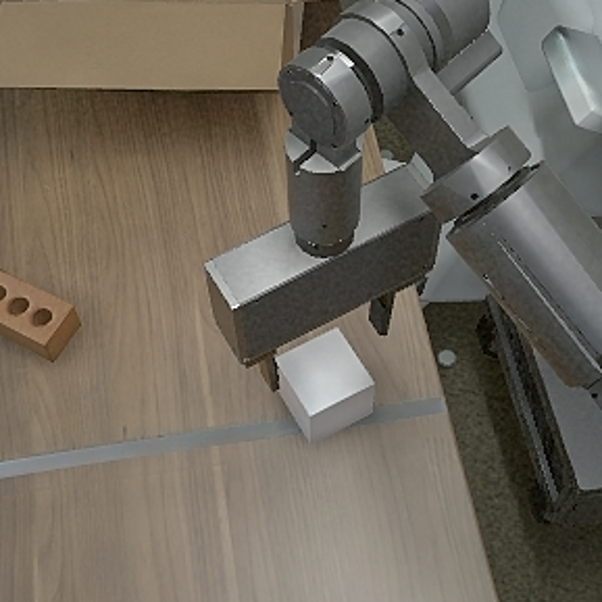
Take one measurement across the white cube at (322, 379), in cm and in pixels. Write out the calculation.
True span ≈ 8.9 cm
Edges: (304, 343), (346, 426)
Span in pixels = √((346 − 304)² + (426 − 343)²) = 93 px
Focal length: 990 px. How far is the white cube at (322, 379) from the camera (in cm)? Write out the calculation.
Distance from the camera = focal length × true span / span in pixels = 990 × 8.9 / 93 = 94.7 cm
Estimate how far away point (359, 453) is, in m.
0.908
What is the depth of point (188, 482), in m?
0.913
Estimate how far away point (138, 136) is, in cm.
111.3
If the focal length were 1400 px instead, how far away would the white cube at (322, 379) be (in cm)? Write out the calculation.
Distance from the camera = focal length × true span / span in pixels = 1400 × 8.9 / 93 = 134.0 cm
